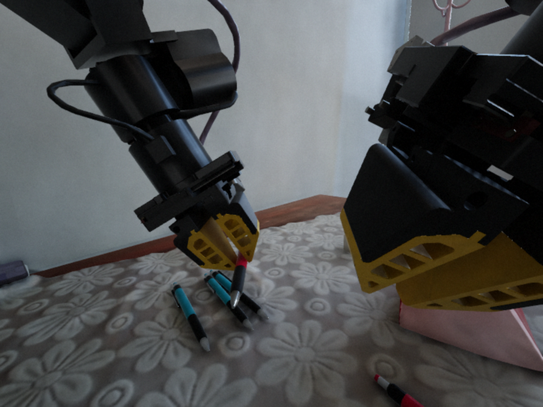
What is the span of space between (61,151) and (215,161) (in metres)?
0.389

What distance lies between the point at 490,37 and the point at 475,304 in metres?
1.722

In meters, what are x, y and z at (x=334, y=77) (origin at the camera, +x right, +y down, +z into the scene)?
(0.247, -0.493, 0.971)

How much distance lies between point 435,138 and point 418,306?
0.273ft

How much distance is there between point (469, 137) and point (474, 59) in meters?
0.021

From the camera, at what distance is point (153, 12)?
490 millimetres

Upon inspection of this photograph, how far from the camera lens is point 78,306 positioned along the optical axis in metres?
0.313

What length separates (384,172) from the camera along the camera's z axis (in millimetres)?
102

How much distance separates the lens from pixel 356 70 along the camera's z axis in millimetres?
1096

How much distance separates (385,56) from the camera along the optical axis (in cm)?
131.4

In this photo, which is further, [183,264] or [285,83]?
[285,83]

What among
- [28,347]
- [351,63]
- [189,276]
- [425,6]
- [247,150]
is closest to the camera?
[28,347]

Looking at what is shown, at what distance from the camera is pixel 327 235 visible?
517 millimetres

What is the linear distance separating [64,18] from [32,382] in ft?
0.942

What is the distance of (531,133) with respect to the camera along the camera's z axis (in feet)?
0.201

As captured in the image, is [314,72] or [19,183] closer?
[19,183]

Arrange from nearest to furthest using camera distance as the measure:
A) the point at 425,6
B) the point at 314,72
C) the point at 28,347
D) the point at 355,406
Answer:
the point at 355,406
the point at 28,347
the point at 314,72
the point at 425,6

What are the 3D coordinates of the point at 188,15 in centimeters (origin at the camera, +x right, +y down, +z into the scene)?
(-18.0, -40.6, 53.8)

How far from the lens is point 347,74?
40.98 inches

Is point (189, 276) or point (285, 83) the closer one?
point (189, 276)

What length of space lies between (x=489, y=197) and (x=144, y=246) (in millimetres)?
545

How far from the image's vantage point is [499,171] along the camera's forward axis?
129.8 centimetres

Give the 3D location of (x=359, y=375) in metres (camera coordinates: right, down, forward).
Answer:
(0.073, 0.143, 0.206)
